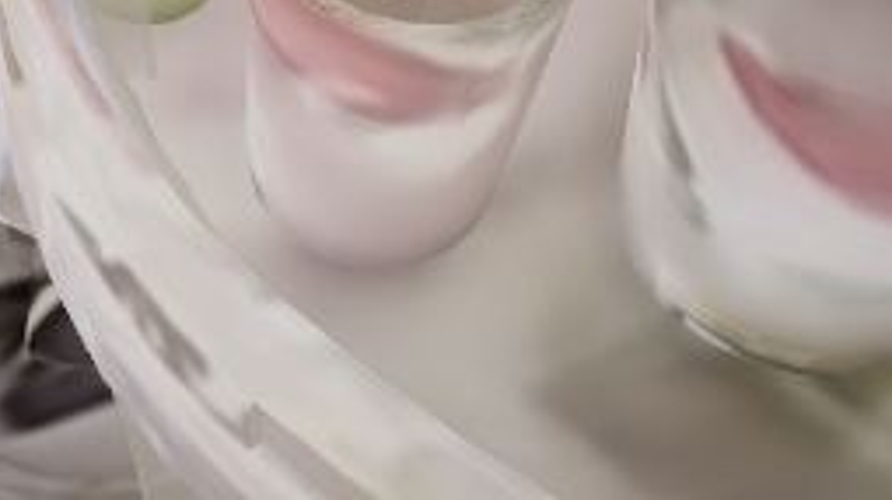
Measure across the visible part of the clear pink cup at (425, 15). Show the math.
Physical span: about 4.8 cm
Endpoints: (248, 15), (566, 15)
Apparent span = 566 - 248 = 318 px
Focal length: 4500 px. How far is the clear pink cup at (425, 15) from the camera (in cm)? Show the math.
Depth = focal length * physical span / apparent span = 4500 * 4.8 / 318 = 67.9 cm
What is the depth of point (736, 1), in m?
0.632
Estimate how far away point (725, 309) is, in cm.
69.1
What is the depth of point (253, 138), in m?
0.703
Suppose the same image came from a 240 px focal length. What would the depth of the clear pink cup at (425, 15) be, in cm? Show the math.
Depth = focal length * physical span / apparent span = 240 * 4.8 / 318 = 3.6 cm
